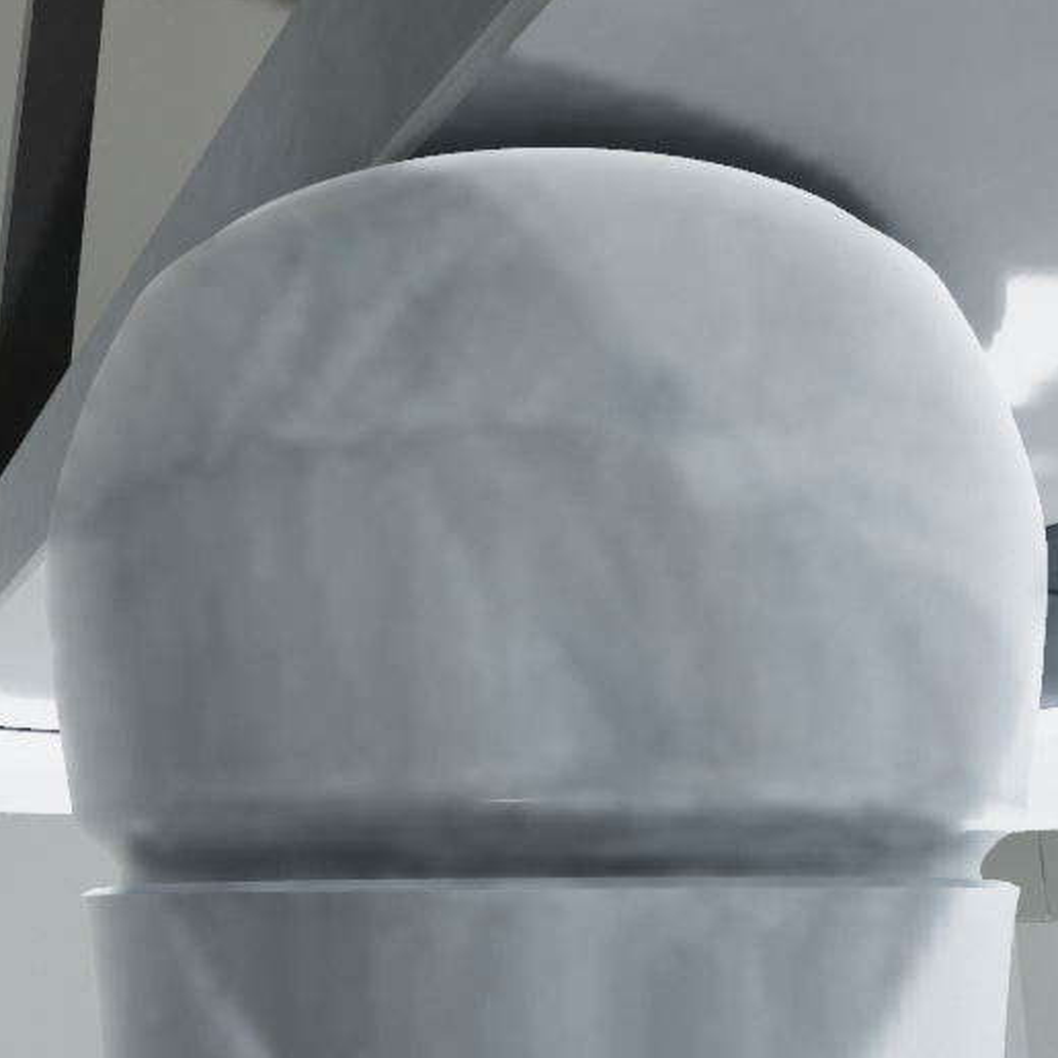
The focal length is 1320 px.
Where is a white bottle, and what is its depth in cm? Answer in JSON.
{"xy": [692, 704], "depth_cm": 6.1}
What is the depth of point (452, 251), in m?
0.067
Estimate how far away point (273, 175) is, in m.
0.098
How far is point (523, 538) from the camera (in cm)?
6.1
